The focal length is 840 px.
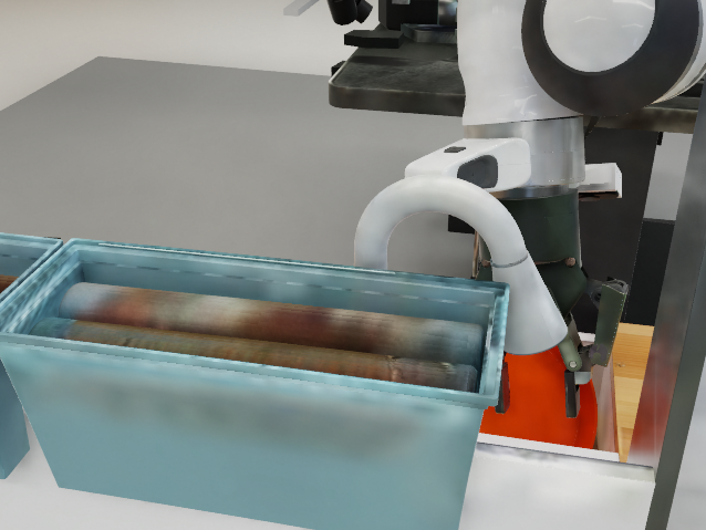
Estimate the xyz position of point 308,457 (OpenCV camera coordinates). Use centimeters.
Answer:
(-2.3, 9.8, 42.9)

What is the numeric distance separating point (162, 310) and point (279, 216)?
165.9 centimetres

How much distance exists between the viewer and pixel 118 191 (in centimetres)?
224.6

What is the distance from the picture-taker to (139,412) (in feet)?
1.437

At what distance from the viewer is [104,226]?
208.2 cm

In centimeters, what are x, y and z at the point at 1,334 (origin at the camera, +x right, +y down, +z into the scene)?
(-17.6, 3.5, 42.0)

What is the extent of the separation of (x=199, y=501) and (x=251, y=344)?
0.105 meters

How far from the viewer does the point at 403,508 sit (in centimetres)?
43.4

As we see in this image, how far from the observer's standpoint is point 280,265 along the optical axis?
479mm

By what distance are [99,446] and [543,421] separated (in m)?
0.383

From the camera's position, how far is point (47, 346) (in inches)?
16.43

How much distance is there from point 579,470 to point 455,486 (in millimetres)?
69

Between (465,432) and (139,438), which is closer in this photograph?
(465,432)

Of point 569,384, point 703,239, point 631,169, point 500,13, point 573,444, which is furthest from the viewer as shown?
point 631,169

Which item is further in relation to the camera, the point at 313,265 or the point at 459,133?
the point at 459,133

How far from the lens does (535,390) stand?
2.324 feet

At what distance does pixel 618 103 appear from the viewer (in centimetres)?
48.1

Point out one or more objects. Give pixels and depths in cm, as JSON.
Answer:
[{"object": "gray faucet", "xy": [464, 198], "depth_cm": 44.4}, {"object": "teal planter", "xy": [326, 346], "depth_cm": 44.3}]
